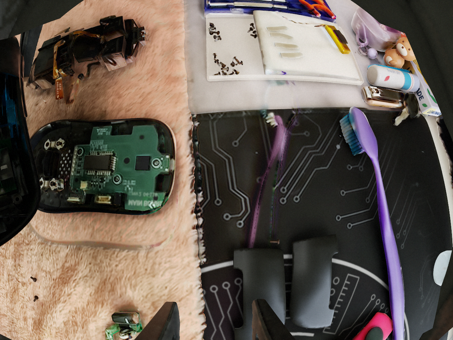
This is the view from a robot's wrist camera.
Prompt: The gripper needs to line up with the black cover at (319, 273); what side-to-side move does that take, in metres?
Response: right by 0.057

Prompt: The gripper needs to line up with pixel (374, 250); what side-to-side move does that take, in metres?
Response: right by 0.104

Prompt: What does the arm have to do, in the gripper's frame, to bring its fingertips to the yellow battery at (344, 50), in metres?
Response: right by 0.102, up by 0.131, forward by 0.097

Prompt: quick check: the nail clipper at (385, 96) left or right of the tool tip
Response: right

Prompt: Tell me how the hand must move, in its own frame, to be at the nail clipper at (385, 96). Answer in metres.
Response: right by 0.134, up by 0.097, forward by 0.083

